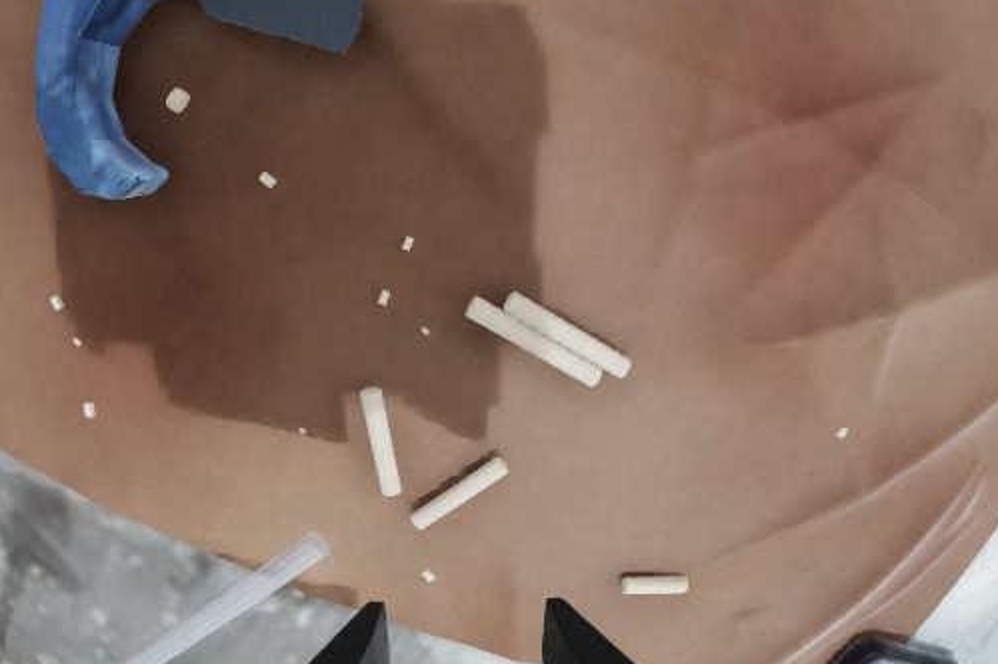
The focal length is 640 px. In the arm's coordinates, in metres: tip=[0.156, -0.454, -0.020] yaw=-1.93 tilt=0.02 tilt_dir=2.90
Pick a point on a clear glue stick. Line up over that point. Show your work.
Clear glue stick: at (291, 565)
Where the gripper would land: (461, 498)
Error right in the image ≈ -0.043 m
Error up in the image ≈ -0.016 m
Image right, in the arm's axes = (cos(yaw), sin(yaw)) = (cos(-1.93), sin(-1.93)) = (-0.352, -0.936)
Image up, in the arm's axes = (-sin(yaw), cos(yaw)) = (0.936, -0.352)
Move = error right × image right + error up × image up = -0.043 × (-0.352, -0.936) + (-0.016) × (0.936, -0.352) = (0.000, 0.046) m
Goal = tip + move = (0.156, -0.454) + (0.000, 0.046) = (0.156, -0.408) m
Length of the move = √(0.000² + 0.046²) = 0.046 m
Lined up before the move (within 0.02 m)? 0.046 ≥ 0.02, so no
